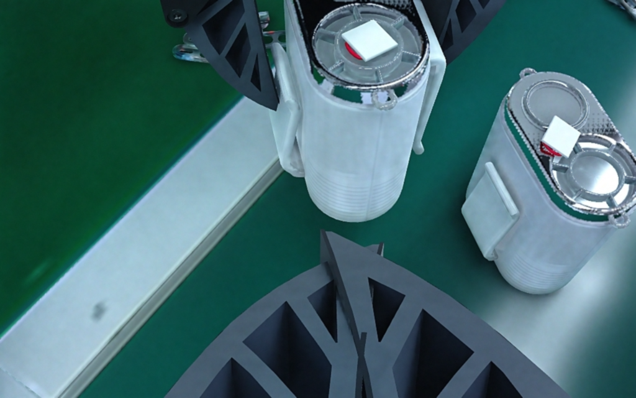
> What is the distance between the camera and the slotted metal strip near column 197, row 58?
368 millimeters.
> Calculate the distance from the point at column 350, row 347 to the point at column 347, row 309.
8 millimeters.
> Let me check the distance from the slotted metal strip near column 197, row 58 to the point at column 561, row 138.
208 millimeters.
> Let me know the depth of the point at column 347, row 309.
82 millimeters.
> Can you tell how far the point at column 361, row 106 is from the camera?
190 millimeters.
